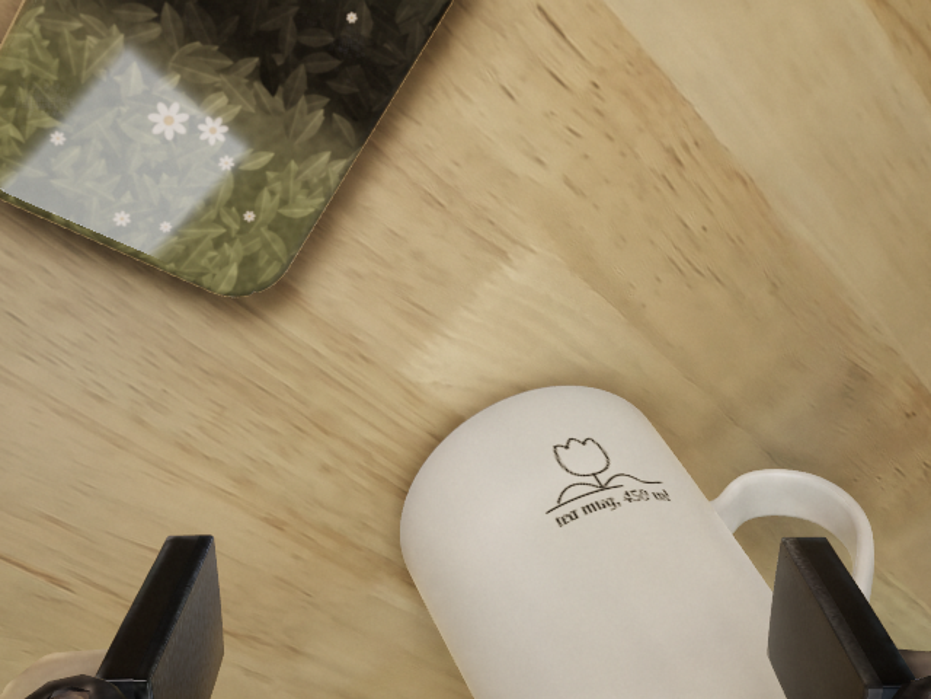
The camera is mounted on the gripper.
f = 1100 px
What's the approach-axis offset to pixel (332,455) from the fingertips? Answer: 11.3cm
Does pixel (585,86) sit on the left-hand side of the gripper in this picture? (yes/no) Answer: no
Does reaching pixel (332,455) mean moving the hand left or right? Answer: left
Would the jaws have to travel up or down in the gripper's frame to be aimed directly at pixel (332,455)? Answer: down
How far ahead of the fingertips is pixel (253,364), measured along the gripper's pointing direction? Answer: 10.1cm
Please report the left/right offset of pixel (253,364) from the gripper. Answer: left: 5.8cm
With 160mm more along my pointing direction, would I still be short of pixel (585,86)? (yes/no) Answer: no
